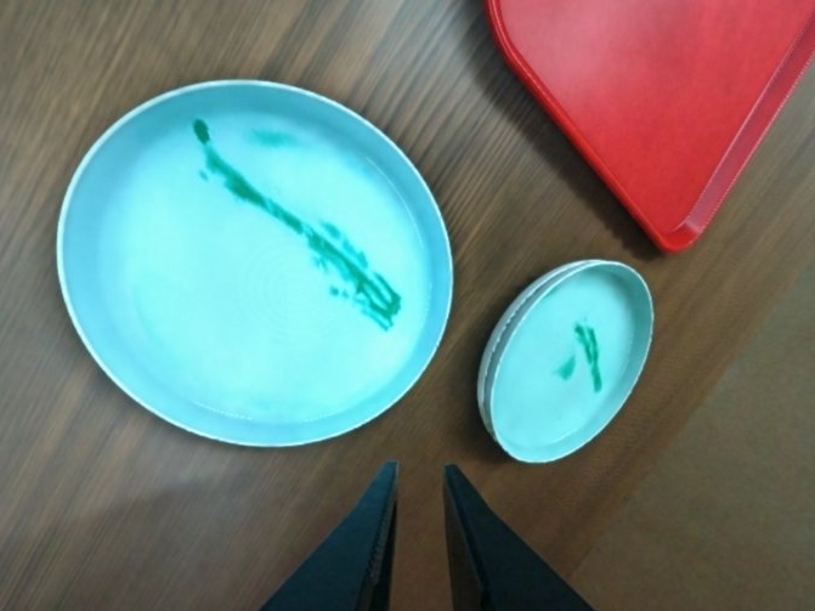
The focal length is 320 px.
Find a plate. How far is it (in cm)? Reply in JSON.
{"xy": [548, 385], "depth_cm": 28.9}
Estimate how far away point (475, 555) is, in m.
0.070
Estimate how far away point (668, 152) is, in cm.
26.4
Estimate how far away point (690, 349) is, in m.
0.404
